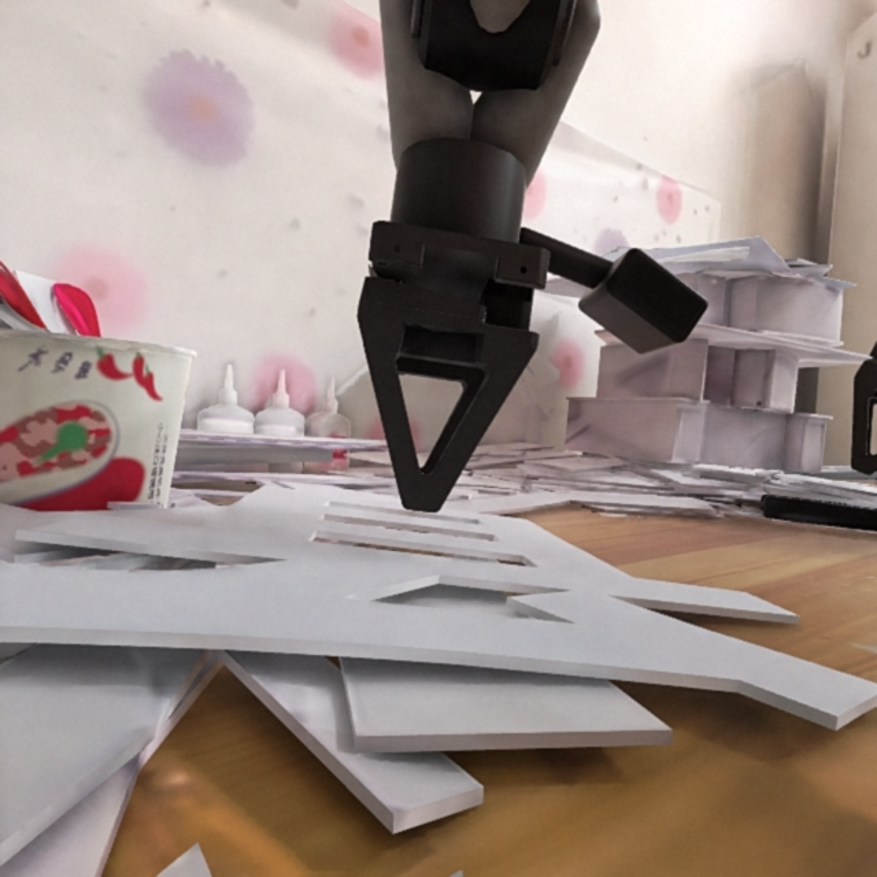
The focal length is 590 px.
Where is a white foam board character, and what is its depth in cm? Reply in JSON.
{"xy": [580, 609], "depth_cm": 17.9}
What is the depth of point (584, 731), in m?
0.110
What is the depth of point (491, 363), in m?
0.217
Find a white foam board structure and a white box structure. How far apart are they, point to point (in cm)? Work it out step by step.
White foam board structure: at (700, 422), depth ≈ 60.2 cm
White box structure: at (695, 373), depth ≈ 59.2 cm
Gap in the image plane ≈ 5.0 cm
Depth gap = 60.2 - 59.2 = 1.0 cm
Distance = √(gap in the image plane² + depth gap²) = √(5.0² + 1.0²) = 5.1 cm
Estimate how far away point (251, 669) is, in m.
0.123
